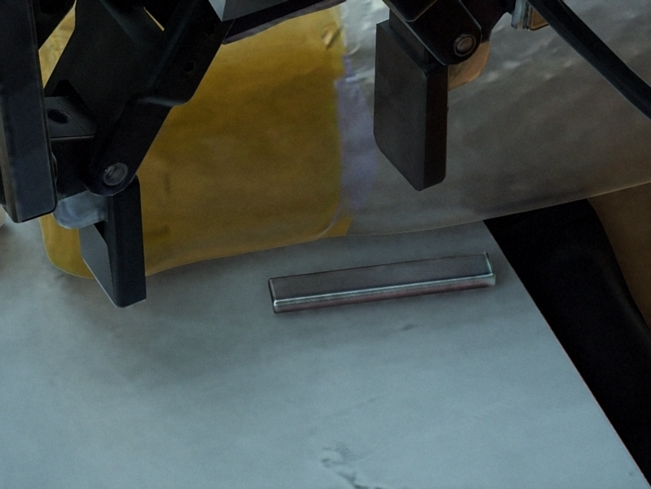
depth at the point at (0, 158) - 0.527 m
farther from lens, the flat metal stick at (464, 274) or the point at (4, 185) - the flat metal stick at (464, 274)
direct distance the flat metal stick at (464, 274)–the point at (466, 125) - 0.040 m
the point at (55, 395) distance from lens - 0.658 m
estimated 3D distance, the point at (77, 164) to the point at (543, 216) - 0.202 m
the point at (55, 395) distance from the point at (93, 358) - 0.016 m
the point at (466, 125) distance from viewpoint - 0.675 m
